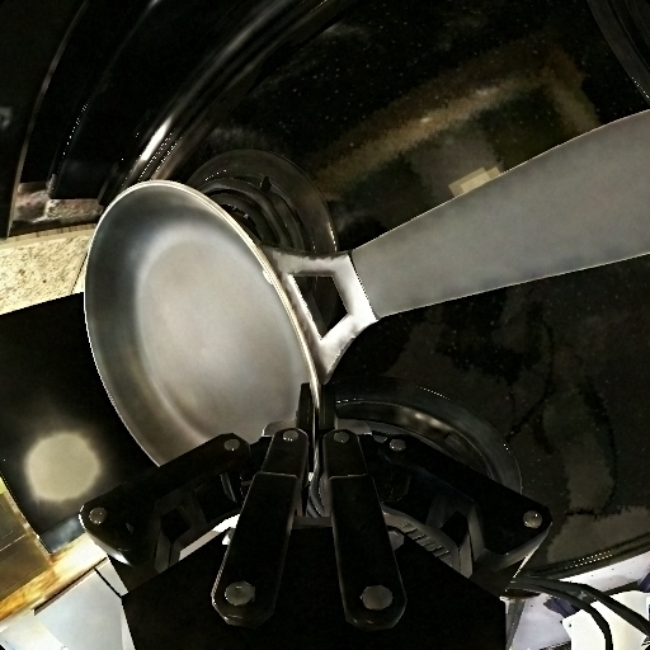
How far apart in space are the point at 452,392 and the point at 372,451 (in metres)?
0.120

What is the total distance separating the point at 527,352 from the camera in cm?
16.5

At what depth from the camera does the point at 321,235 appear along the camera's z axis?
7.97 inches

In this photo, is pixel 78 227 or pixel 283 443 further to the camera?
pixel 78 227

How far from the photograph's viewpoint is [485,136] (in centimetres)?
14.2

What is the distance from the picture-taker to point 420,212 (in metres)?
0.174

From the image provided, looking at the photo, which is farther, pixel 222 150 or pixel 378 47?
pixel 222 150

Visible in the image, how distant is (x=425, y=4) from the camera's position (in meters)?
0.122

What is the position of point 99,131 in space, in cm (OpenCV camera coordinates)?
(-21.5, -18.5, 20.5)

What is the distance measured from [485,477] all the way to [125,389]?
26.4cm

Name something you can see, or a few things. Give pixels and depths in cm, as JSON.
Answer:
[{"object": "grey frying pan", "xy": [213, 351], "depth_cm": 19.2}]

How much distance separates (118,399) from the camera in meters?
0.221

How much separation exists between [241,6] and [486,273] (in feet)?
0.894

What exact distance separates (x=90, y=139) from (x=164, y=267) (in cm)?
18.4

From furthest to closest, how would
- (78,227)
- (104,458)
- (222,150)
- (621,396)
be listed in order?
(78,227) → (104,458) → (222,150) → (621,396)

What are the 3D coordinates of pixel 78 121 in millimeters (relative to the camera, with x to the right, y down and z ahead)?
(-223, -184, 178)

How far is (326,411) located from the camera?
116mm

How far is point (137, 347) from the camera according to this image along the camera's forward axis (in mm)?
230
